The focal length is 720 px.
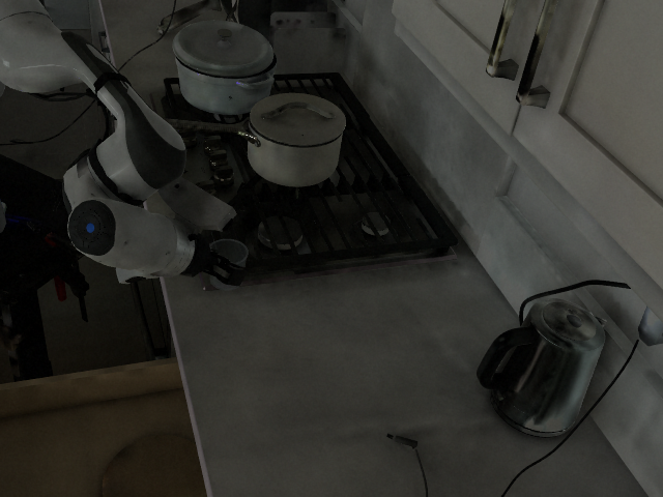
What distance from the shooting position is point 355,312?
1308 millimetres

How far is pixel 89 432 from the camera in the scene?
1.255m

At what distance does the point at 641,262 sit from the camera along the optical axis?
2.037 feet

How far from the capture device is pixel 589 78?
669 millimetres

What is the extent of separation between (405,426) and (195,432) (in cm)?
32.4

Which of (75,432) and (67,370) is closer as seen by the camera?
(75,432)

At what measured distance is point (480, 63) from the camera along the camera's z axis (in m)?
0.829

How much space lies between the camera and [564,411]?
1.103 metres

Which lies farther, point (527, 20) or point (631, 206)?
point (527, 20)

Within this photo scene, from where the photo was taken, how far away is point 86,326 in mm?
2458

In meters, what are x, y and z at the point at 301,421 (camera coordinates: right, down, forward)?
(-0.045, 0.267, 1.103)

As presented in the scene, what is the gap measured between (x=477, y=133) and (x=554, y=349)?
0.538 metres

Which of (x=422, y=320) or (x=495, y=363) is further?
(x=422, y=320)

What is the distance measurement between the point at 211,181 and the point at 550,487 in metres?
0.863

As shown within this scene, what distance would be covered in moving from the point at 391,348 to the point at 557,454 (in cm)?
31.7

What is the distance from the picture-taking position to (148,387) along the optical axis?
4.350 feet

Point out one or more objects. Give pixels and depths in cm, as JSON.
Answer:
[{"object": "saucepan lid", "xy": [319, 115], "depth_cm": 151.3}, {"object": "steel electric kettle", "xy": [540, 383], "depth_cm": 107.8}, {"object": "stovetop grate", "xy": [366, 127], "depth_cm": 175.0}, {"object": "white saucepan", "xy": [277, 169], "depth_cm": 146.5}]

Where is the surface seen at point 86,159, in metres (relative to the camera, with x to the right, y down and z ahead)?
(-0.332, -0.120, 0.971)
